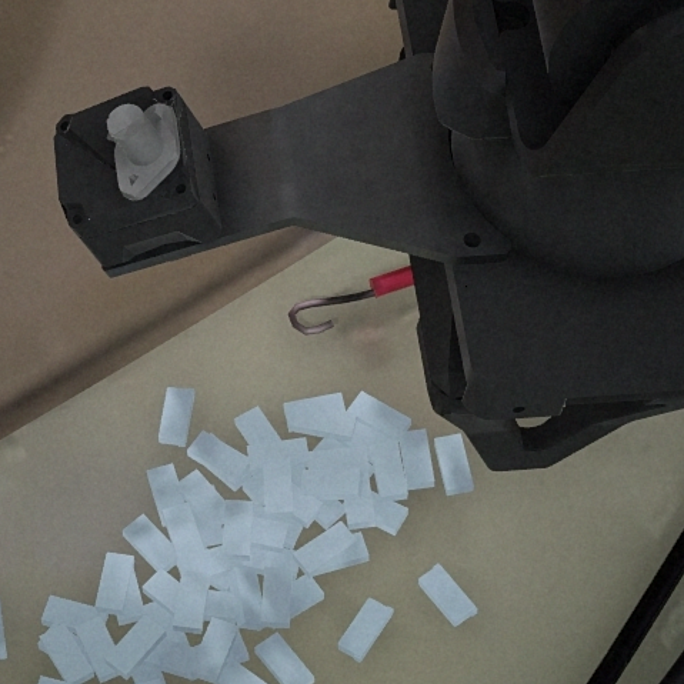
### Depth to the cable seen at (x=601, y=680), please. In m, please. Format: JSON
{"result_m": 0.760}

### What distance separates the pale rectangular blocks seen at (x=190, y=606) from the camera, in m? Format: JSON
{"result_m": 0.767}

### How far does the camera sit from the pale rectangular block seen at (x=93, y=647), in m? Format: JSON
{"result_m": 0.765}

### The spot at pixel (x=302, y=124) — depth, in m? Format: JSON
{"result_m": 0.678}

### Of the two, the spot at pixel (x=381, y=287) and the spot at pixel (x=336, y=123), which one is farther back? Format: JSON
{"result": "spot at pixel (x=381, y=287)"}

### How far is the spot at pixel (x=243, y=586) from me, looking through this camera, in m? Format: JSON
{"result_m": 0.773}

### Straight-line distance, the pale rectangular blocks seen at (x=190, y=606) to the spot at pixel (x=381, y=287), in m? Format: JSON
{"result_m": 0.092}

